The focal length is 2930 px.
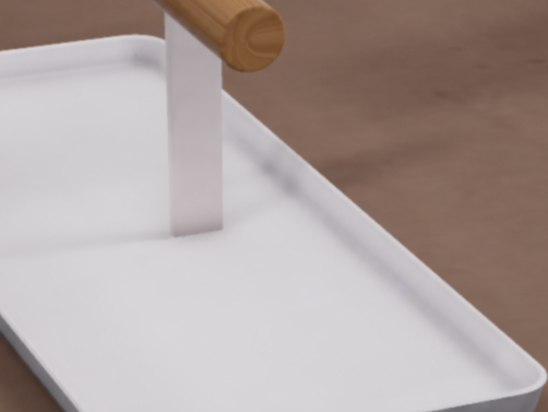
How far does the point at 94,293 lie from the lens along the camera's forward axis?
0.71 metres

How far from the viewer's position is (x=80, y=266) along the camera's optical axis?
0.72 meters

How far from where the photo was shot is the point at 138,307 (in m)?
0.70

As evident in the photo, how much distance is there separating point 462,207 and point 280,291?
0.256 ft

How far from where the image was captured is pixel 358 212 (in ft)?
2.43

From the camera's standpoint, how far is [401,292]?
71.4cm

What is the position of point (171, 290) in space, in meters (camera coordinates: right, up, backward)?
(-0.025, -0.020, -0.713)

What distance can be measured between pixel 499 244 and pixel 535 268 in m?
0.02

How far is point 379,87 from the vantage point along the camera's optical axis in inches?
33.50

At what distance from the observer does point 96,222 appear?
750 millimetres

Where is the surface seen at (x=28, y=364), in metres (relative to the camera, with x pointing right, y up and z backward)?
(-0.056, -0.036, -0.672)

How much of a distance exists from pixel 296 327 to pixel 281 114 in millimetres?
145

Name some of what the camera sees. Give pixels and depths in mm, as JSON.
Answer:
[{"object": "white towel rack", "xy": [121, 239], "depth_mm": 740}]

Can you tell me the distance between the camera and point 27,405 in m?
0.66

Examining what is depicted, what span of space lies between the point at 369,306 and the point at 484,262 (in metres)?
0.04
